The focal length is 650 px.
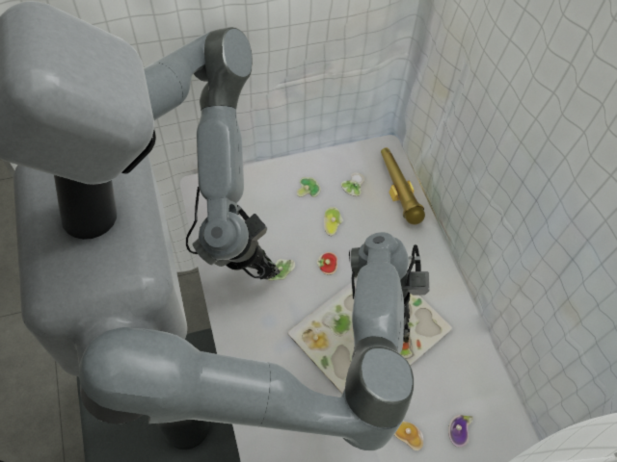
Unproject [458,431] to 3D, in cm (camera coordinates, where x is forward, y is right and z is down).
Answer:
(137.6, 31.7, 42.5)

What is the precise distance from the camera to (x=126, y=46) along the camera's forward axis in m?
0.67

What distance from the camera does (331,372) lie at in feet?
4.70

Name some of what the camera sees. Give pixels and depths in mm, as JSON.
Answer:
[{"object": "gold toy microphone", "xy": [417, 213], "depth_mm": 1600}]

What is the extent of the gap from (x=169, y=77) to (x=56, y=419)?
1.42 m

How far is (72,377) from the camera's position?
2172 millimetres

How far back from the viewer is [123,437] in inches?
71.99

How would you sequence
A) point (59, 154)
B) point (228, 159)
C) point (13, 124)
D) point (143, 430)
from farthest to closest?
1. point (143, 430)
2. point (228, 159)
3. point (59, 154)
4. point (13, 124)

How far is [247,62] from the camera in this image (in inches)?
50.01

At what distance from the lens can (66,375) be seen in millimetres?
2174

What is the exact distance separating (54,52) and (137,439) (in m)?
1.47

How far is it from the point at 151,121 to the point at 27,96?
0.12m

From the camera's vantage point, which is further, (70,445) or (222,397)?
(70,445)

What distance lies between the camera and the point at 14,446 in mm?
2053

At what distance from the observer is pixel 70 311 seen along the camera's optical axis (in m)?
0.83

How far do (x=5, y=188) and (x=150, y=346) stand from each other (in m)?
2.02

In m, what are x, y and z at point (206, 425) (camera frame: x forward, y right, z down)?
(1.800, -0.281, 0.540)

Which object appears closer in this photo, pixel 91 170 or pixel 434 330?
pixel 91 170
